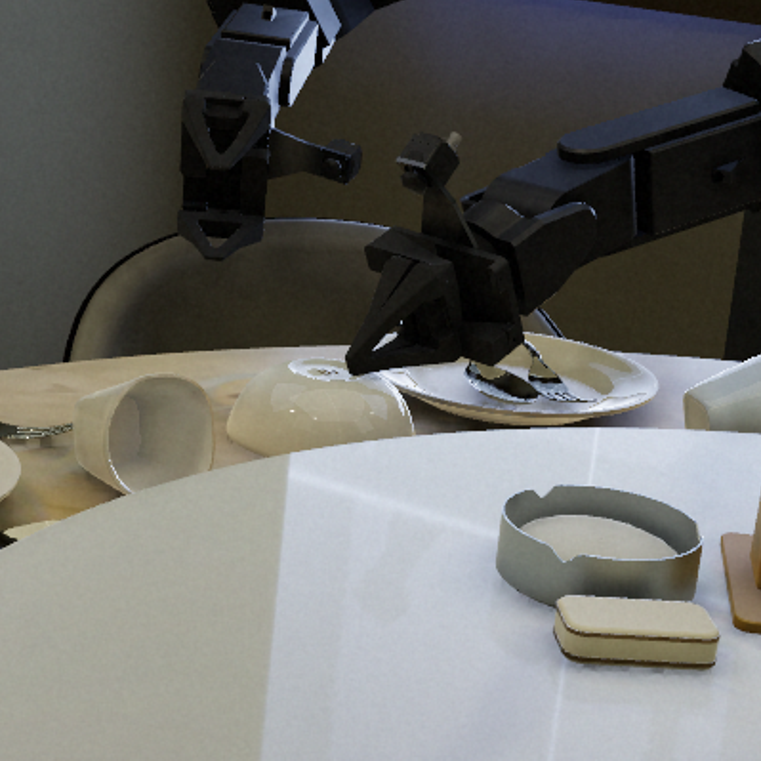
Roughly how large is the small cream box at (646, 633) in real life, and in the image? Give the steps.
Real size ≈ 7.5 cm
Endpoints: (553, 628), (720, 637)
Apparent size = √((720 - 553)² + (637 - 628)²) = 167 px
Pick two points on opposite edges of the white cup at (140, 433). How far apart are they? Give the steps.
Real size ≈ 8.4 cm
Endpoints: (74, 453), (213, 412)
Apparent size = √((213 - 74)² + (453 - 412)²) = 145 px
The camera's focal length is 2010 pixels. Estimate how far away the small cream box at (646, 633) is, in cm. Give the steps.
Depth = focal length · real size / apparent size = 2010 · 7.5 / 167 = 90.3 cm
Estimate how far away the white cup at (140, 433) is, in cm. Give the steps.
Depth = focal length · real size / apparent size = 2010 · 8.4 / 145 = 116.4 cm
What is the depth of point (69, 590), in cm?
92.3
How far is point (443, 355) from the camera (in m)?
1.26
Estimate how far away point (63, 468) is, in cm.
116.2
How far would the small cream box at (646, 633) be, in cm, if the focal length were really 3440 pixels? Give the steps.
Depth = focal length · real size / apparent size = 3440 · 7.5 / 167 = 154.5 cm
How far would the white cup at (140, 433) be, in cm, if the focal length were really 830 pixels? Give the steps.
Depth = focal length · real size / apparent size = 830 · 8.4 / 145 = 48.1 cm
